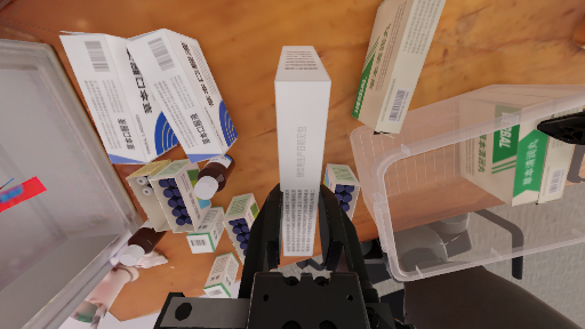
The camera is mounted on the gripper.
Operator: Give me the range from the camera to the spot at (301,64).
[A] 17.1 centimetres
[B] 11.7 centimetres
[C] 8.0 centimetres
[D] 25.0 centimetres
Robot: B
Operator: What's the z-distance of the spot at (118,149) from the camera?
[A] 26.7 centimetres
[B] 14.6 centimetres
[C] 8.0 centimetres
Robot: A
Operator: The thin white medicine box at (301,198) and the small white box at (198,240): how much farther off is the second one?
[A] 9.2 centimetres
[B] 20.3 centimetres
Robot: B
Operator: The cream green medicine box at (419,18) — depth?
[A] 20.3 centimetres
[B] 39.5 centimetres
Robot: A
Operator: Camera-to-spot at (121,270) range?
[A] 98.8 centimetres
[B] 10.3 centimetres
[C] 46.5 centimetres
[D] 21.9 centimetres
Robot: C
